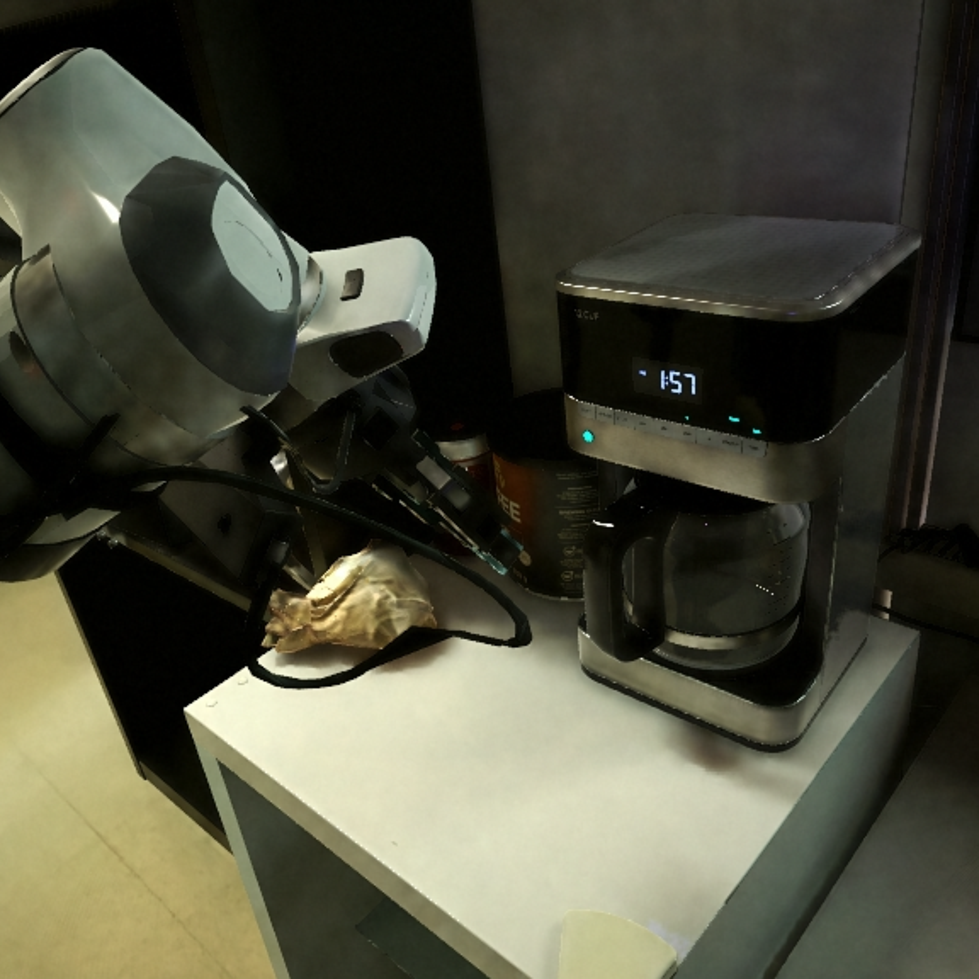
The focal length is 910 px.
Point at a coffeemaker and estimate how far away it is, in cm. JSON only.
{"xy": [741, 403], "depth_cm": 58.7}
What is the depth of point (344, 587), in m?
0.89
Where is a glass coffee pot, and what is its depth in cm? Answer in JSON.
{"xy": [696, 544], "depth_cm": 67.7}
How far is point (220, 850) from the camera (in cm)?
175.5
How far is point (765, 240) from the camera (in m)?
0.66
